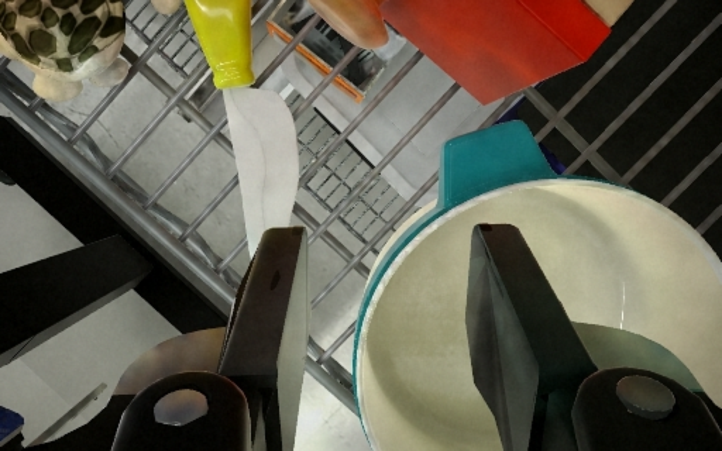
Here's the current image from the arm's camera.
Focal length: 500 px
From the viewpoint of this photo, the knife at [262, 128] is 0.200 m away.
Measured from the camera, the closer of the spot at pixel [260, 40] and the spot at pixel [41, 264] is the spot at pixel [41, 264].
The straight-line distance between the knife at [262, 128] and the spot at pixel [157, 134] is 0.804 m.
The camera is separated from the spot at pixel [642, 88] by 0.551 m.
